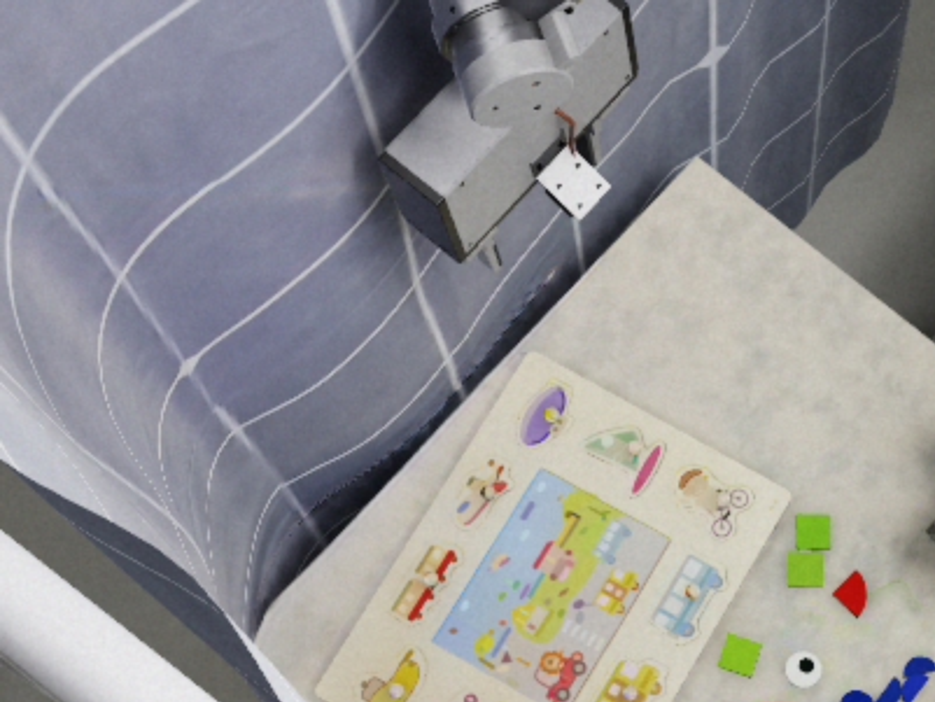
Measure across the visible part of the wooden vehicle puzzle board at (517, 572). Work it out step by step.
True span ≈ 21.9 cm
Edges: (423, 517), (687, 673)
Span in pixels = √((687 - 423)² + (673 - 517)²) = 307 px
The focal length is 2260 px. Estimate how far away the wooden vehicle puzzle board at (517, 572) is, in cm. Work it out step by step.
Distance from the camera = focal length × true span / span in pixels = 2260 × 21.9 / 307 = 161.2 cm
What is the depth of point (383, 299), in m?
1.421
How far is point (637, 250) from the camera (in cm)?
168.1
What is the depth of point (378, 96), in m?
1.215
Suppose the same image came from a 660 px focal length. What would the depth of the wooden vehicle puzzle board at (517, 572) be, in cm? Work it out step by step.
Distance from the camera = focal length × true span / span in pixels = 660 × 21.9 / 307 = 47.1 cm
